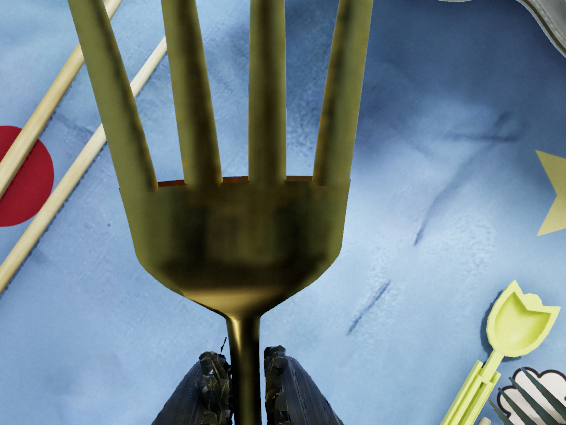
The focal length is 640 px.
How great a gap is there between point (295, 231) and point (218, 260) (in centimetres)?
1.1

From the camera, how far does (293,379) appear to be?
8.5 centimetres

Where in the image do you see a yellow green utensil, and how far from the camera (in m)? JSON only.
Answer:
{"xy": [512, 320], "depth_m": 0.267}

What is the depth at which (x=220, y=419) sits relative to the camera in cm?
8.0

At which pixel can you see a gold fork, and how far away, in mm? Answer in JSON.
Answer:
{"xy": [253, 268], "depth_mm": 82}

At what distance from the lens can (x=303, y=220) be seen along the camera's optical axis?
0.08m

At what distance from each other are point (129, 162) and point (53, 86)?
0.22m

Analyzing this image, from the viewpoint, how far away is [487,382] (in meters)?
0.26

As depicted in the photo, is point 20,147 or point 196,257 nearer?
point 196,257

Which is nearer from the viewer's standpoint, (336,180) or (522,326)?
(336,180)

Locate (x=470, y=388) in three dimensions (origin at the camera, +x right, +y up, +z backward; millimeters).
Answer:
(76, -71, -262)

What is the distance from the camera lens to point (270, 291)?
8.4cm

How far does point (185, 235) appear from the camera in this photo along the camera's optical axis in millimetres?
78

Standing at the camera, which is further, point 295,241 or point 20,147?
point 20,147

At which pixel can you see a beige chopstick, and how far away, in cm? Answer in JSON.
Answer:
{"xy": [37, 120], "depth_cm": 26.7}

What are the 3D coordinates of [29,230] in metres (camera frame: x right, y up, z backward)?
(-0.105, -0.007, -0.265)

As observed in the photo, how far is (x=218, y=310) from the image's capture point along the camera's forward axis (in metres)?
0.08

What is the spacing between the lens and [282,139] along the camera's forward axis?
0.07m
